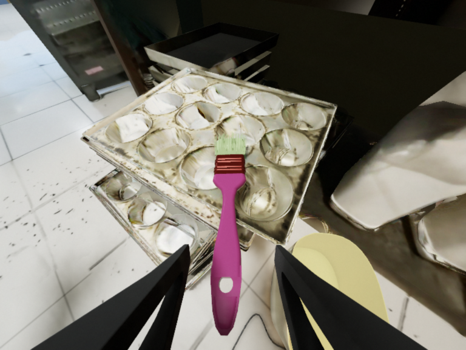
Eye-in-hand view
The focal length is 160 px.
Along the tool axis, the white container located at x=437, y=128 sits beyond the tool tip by 172 mm.
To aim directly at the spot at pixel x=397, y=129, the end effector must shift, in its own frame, up.
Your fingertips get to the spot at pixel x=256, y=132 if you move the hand 40 mm right, 62 mm up and 196 mm forward.
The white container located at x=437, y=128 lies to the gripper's right.
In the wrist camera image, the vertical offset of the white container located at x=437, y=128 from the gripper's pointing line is 70 mm up.
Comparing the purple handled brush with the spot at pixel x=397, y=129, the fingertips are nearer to the purple handled brush.
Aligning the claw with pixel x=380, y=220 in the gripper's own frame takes 295 mm right and 108 mm down.
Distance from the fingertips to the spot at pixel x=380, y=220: 369 mm.
